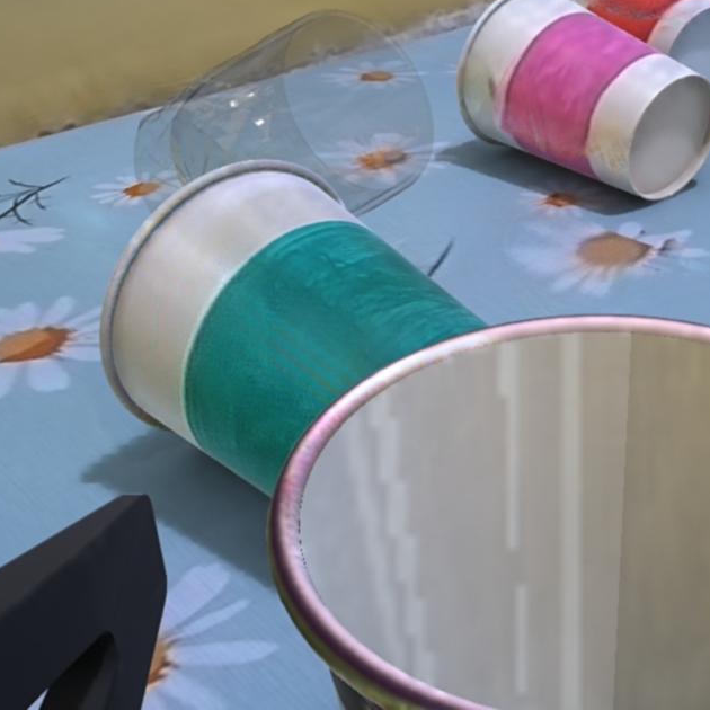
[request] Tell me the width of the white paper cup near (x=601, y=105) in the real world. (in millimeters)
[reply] Just about 61 mm.
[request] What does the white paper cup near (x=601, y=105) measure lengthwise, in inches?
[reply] close to 4.4 in
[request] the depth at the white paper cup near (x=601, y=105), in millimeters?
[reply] 407 mm from the camera.
